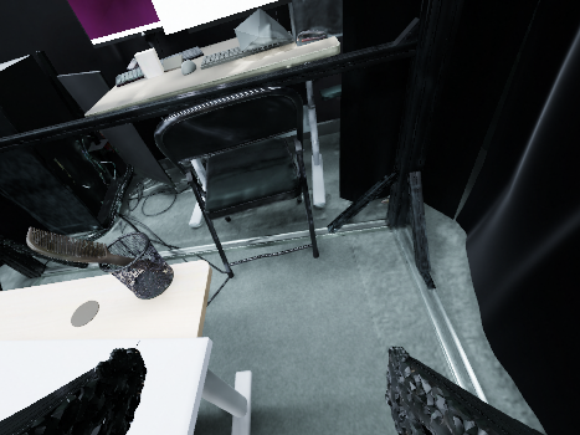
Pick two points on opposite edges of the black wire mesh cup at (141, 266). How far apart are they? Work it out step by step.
True span ≈ 12.9 cm
Edges: (111, 242), (168, 287)
Apparent span = √((168 - 111)² + (287 - 242)²) = 73 px
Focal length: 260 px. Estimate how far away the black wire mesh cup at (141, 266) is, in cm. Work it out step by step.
Depth = focal length · true span / apparent span = 260 · 12.9 / 73 = 45.9 cm
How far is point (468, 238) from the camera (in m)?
1.038
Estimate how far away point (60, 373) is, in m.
0.414
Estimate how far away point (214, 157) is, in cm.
121.8
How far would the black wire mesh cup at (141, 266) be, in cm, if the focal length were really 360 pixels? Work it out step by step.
Depth = focal length · true span / apparent span = 360 · 12.9 / 73 = 63.6 cm
